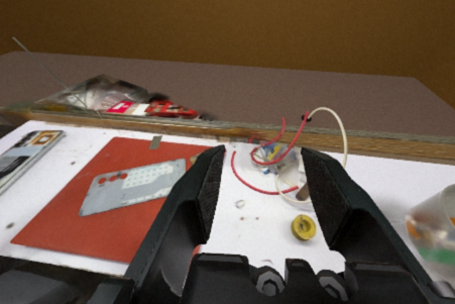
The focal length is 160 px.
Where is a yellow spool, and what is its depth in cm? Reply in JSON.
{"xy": [305, 225], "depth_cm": 23.3}
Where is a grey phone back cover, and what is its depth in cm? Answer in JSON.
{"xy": [116, 194], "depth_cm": 26.4}
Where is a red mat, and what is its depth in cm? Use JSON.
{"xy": [120, 228], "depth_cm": 23.0}
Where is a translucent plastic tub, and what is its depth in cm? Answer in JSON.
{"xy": [433, 233], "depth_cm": 19.2}
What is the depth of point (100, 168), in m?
0.299
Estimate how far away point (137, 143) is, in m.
0.341
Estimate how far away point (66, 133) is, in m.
0.360
